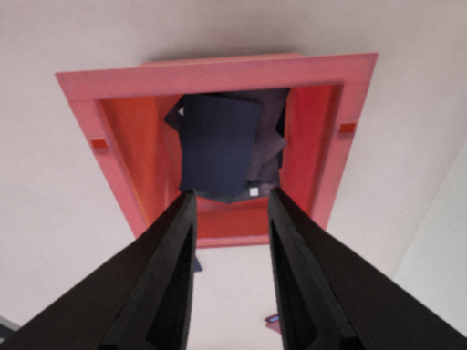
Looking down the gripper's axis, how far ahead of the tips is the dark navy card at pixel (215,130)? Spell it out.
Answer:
Eight centimetres.
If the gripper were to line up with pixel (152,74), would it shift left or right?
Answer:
Left.
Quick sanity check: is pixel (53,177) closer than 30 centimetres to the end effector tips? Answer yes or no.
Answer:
Yes.
